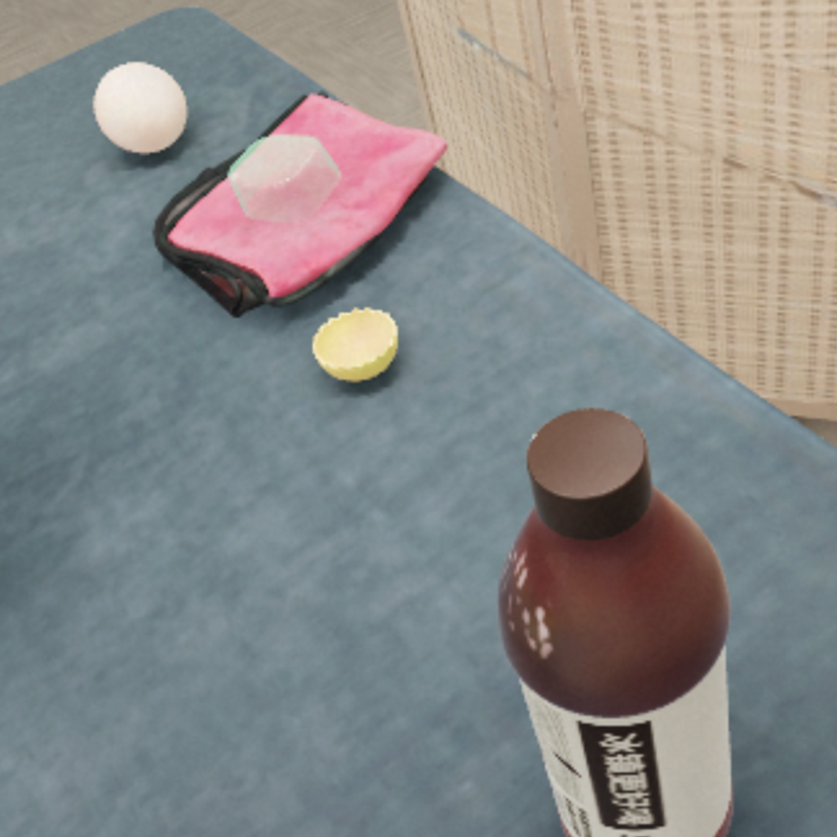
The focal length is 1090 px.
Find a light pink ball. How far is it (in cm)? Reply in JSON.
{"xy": [138, 120], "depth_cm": 76.3}
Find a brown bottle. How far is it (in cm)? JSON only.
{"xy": [626, 605], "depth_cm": 27.7}
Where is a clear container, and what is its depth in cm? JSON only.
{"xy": [285, 176], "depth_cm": 64.8}
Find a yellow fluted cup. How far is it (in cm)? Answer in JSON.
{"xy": [347, 352], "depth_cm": 61.2}
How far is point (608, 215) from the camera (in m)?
1.322
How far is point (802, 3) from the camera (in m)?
1.058
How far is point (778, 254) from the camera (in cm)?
129.0
